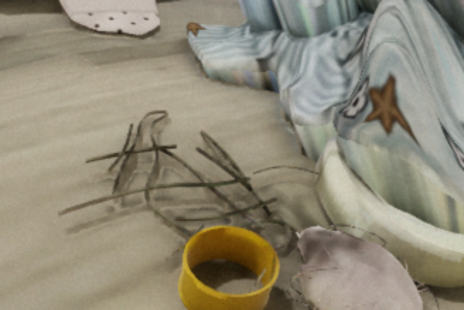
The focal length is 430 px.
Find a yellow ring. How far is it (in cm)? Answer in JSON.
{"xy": [197, 295], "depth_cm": 7.6}
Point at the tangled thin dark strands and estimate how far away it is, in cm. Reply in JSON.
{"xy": [251, 188], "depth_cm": 10.6}
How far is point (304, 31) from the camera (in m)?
0.150
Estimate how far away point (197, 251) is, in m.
0.086
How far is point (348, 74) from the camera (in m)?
0.134
